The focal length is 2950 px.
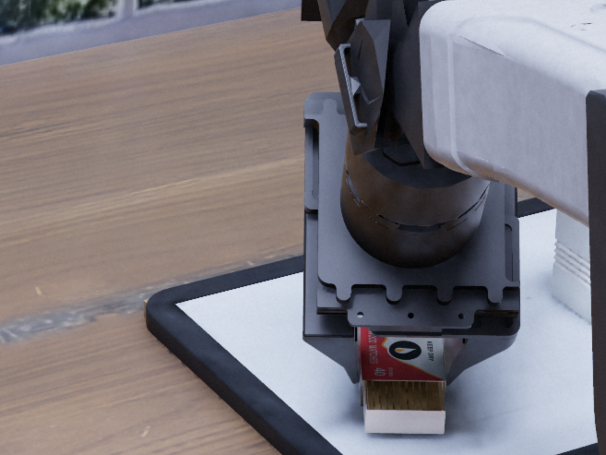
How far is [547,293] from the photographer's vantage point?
1335 mm

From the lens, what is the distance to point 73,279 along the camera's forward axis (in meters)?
1.358

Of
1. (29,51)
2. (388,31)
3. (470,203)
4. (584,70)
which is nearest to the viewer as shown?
(584,70)

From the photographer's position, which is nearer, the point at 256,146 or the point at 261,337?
the point at 261,337

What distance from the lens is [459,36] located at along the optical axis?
959mm

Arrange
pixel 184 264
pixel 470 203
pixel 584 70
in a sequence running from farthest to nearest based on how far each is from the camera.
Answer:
pixel 184 264
pixel 470 203
pixel 584 70

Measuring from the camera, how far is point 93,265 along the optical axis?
1.371 m

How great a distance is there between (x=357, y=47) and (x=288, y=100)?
51.4 cm

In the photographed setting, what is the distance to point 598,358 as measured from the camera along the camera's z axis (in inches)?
32.39

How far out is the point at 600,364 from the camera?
0.821 metres

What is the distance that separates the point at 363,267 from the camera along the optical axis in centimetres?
116.5

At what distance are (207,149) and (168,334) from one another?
0.209 meters

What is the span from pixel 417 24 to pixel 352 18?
0.104 m

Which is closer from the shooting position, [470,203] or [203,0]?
[470,203]

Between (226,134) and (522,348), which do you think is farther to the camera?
(226,134)

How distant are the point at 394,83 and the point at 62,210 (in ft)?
1.425

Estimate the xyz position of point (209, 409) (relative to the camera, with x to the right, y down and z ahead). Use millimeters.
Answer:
(-40, 77, 1256)

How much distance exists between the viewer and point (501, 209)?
1173mm

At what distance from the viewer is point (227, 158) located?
4.844 feet

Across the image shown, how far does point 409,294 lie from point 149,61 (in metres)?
0.447

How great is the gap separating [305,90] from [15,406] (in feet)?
1.161

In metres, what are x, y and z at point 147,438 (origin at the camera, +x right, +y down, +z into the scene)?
(-0.065, 0.088, 1.233)

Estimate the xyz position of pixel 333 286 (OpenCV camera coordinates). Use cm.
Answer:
(1.2, 2.3, 116.6)
